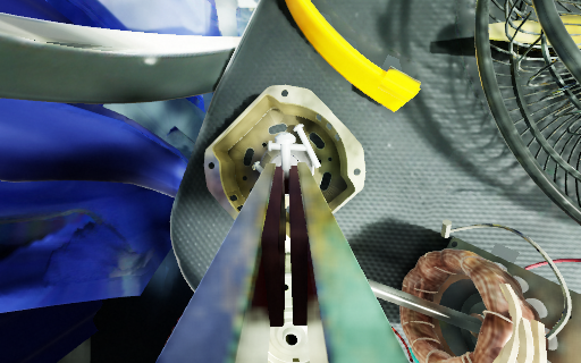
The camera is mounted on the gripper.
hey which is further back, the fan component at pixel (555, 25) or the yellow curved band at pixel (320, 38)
The yellow curved band.
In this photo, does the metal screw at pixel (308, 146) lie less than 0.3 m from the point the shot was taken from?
Yes.
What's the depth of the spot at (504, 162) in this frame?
0.139 m.
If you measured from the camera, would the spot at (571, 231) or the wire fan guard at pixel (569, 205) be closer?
The wire fan guard at pixel (569, 205).
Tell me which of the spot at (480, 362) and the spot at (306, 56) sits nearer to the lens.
The spot at (480, 362).
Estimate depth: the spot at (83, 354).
0.891 m.
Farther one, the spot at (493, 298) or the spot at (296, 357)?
The spot at (296, 357).
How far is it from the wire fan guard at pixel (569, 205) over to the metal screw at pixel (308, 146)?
0.142 m.
